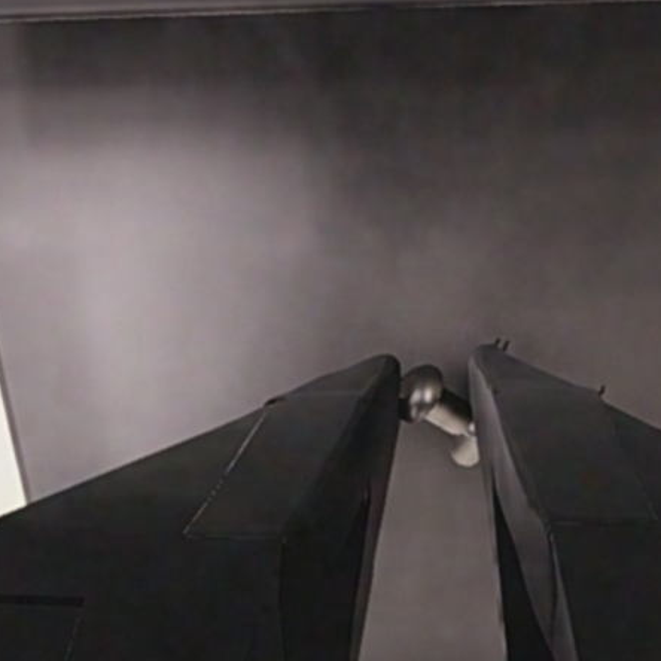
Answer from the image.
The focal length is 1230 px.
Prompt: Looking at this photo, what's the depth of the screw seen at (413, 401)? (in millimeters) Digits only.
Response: 160

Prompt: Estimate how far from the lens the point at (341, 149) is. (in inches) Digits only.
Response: 6.8

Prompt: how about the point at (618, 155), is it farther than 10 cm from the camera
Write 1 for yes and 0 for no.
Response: 1

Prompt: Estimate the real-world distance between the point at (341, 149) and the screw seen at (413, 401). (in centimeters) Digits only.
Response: 3.8

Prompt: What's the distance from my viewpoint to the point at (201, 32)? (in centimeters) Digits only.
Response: 16.4

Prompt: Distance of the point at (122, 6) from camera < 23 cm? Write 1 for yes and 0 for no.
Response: 1

